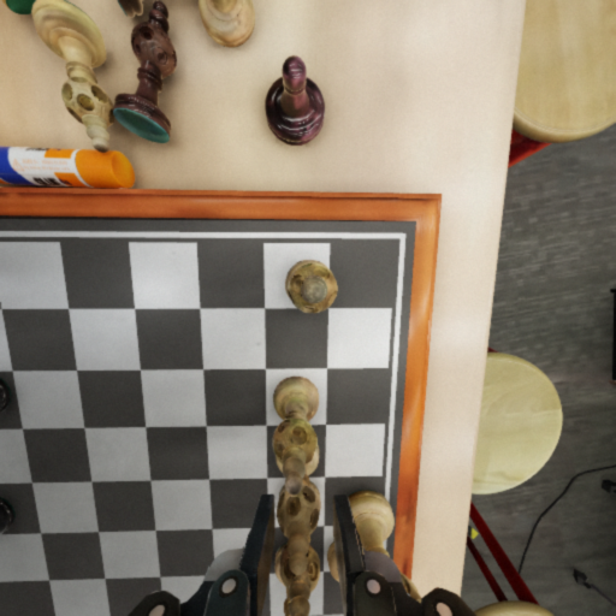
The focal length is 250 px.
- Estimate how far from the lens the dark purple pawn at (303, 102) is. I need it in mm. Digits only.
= 138
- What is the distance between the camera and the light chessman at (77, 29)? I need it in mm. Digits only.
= 127
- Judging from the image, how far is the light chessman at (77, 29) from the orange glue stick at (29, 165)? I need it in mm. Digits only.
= 75
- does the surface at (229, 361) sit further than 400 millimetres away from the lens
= Nope.
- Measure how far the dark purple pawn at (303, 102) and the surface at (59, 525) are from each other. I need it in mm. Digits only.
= 317
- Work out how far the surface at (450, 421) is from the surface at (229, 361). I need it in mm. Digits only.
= 172
